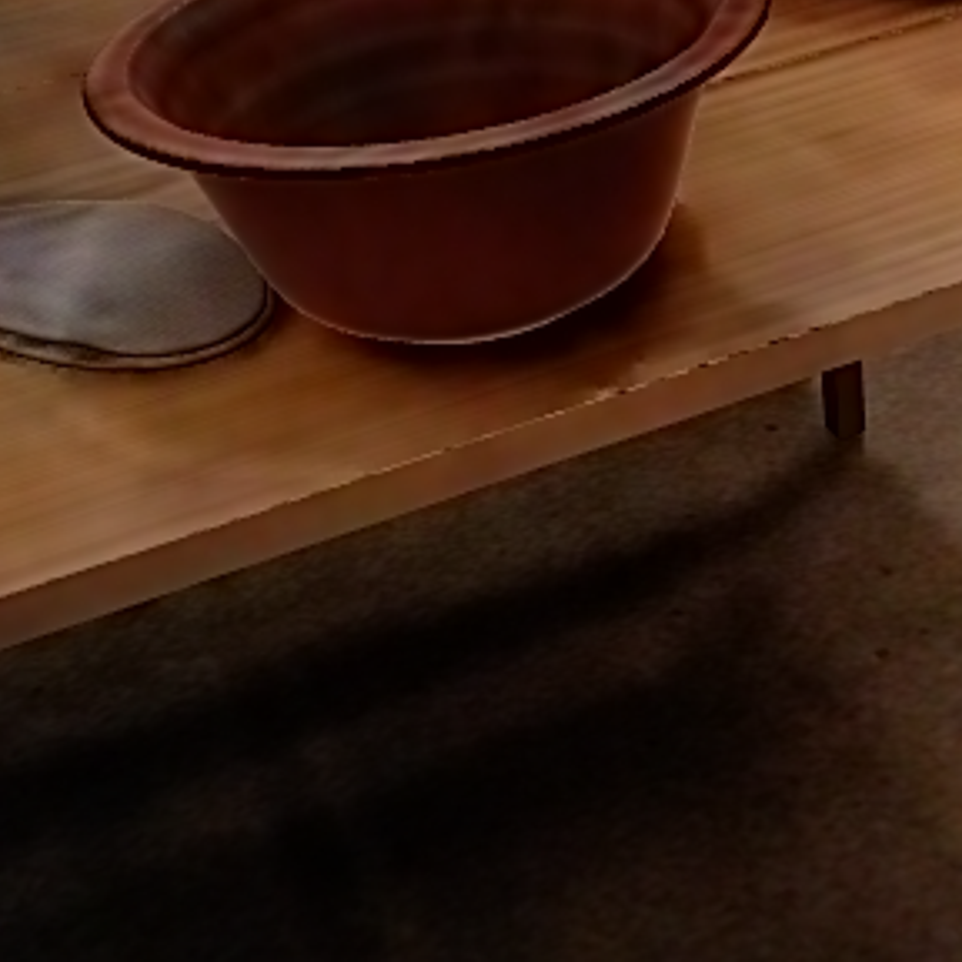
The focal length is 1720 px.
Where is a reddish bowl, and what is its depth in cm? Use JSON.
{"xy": [536, 125], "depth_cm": 35.3}
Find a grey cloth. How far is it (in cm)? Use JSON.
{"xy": [75, 295], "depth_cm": 44.8}
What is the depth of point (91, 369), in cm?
42.8
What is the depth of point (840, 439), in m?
1.139
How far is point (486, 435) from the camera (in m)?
0.388
